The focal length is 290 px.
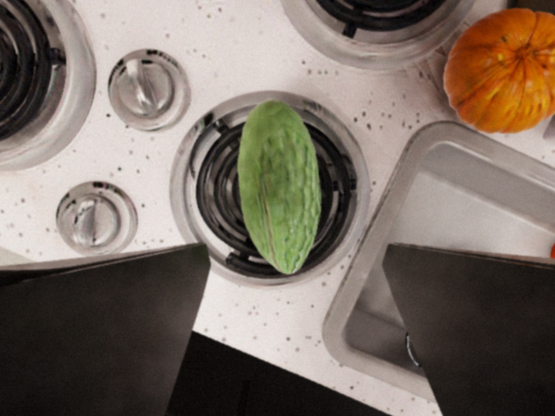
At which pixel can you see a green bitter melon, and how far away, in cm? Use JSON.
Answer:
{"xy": [273, 216], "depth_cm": 13.8}

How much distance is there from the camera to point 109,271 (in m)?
0.047

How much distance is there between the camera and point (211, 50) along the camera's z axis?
0.186 meters

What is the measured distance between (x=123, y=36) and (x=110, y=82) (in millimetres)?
32

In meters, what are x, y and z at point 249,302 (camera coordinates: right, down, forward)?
(-0.019, 0.066, 0.202)

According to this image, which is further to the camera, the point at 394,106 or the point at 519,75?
the point at 394,106

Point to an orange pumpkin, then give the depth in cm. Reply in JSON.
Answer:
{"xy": [514, 65], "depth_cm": 14.1}

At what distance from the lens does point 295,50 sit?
18.5 cm

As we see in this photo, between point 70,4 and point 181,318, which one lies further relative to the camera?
point 70,4

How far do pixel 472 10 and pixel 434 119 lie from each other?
72 mm

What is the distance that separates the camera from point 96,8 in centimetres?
18.5

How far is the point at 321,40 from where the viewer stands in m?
0.176

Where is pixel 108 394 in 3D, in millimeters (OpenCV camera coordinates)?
(-28, 31, 49)

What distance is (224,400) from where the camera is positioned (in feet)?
1.317

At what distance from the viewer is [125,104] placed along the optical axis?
18.0 centimetres

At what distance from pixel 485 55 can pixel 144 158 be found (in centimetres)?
20.8

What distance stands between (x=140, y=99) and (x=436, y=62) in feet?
0.622

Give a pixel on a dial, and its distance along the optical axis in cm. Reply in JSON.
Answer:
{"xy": [97, 225], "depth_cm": 18.8}

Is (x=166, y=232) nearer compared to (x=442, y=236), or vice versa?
(x=166, y=232)

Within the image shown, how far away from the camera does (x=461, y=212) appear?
25.9cm
